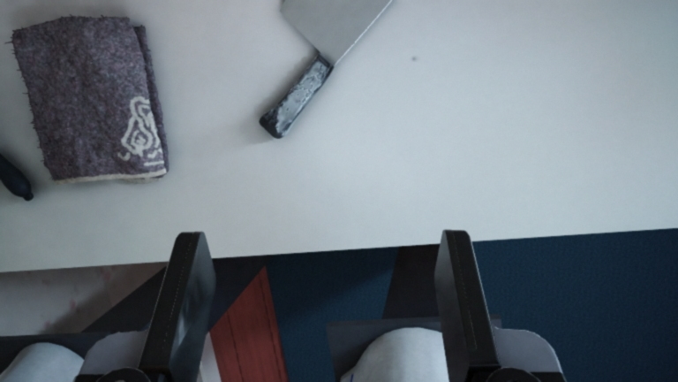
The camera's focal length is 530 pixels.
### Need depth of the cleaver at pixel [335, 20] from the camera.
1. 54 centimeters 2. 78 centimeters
1.

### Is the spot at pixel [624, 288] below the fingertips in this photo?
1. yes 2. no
1.

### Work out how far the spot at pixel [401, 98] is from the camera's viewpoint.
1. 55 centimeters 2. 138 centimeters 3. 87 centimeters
1.

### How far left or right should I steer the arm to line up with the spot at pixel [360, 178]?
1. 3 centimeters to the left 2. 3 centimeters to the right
2.

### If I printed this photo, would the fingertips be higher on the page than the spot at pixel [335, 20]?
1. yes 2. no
2.

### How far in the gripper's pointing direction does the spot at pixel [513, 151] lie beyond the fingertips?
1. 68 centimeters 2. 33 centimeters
2.

